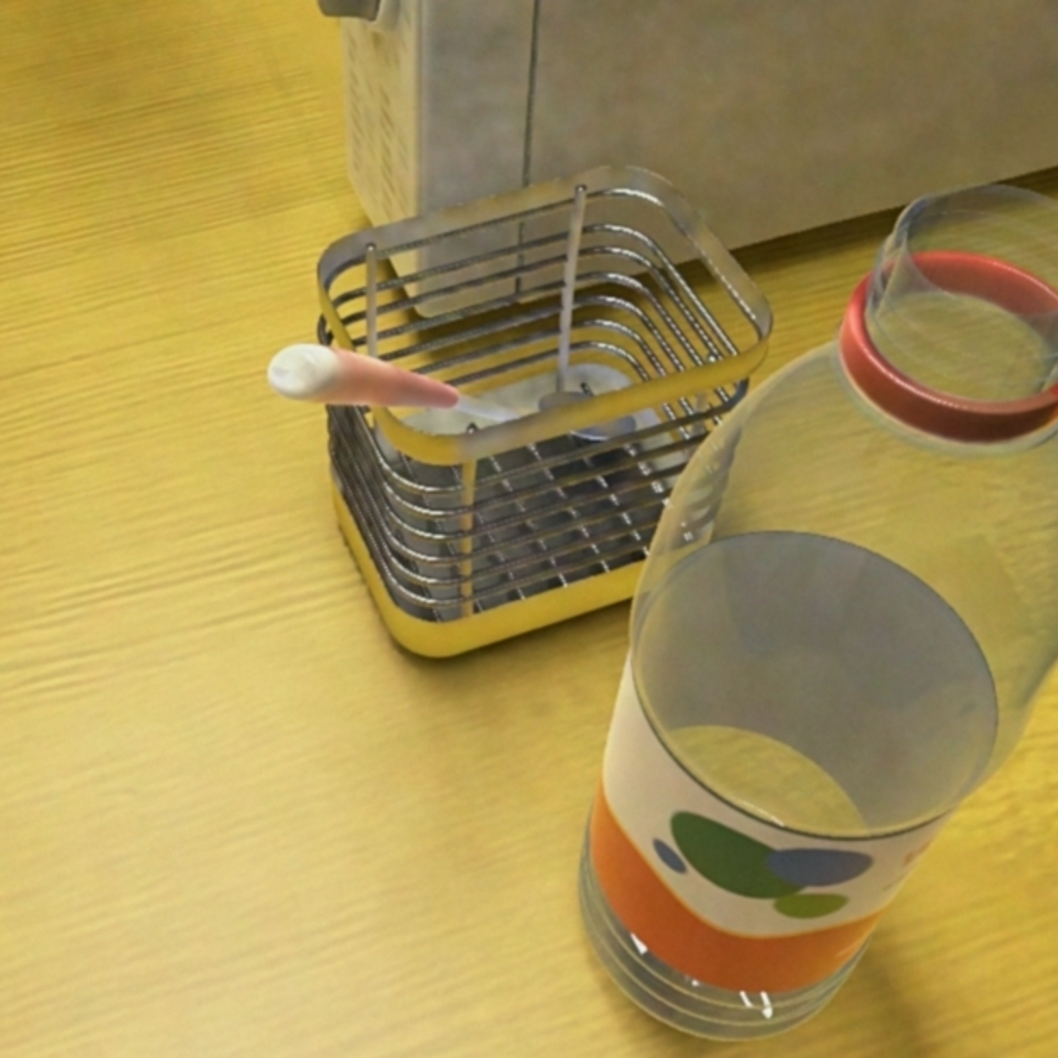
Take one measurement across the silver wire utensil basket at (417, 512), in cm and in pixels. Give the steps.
Physical size ≈ 11.9 cm
Edge pixels: (496, 195), (604, 605)
Size in pixels = √((604 - 496)² + (605 - 195)²) = 424 px
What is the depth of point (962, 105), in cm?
46.8
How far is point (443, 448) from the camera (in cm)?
32.8
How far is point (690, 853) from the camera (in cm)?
26.2
